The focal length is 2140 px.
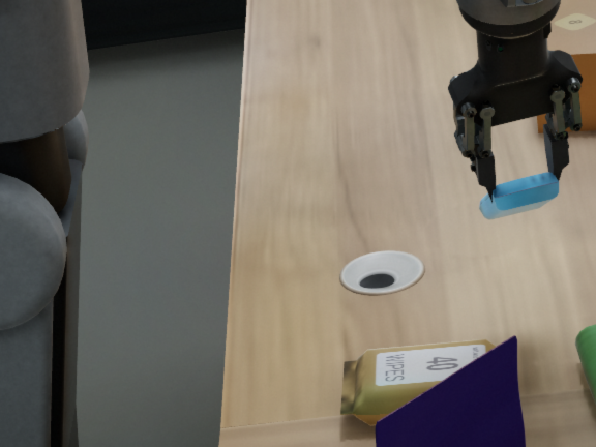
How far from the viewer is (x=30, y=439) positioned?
192.7 centimetres

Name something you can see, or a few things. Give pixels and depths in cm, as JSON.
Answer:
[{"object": "small light blue packet", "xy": [540, 195], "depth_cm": 158.7}]

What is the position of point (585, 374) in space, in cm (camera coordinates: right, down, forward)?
(21.5, 11.3, 160.1)

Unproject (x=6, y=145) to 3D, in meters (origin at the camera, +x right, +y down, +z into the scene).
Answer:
(-0.250, -0.067, 1.836)

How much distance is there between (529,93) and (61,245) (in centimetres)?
48.0

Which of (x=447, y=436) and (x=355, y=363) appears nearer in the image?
(x=447, y=436)

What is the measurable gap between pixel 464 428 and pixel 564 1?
827 mm

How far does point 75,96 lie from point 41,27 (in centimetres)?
8.4

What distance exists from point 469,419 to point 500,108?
29.0cm

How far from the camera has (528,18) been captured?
1.439 m

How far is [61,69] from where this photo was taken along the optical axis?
179.4 cm

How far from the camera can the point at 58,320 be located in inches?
74.79

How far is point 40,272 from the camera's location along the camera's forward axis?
1808 mm

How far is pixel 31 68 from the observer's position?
1773 mm

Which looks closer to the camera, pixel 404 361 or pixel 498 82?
pixel 498 82

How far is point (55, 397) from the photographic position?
1938 millimetres

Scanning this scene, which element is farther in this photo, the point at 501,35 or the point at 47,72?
the point at 47,72

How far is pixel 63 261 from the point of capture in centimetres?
182.1
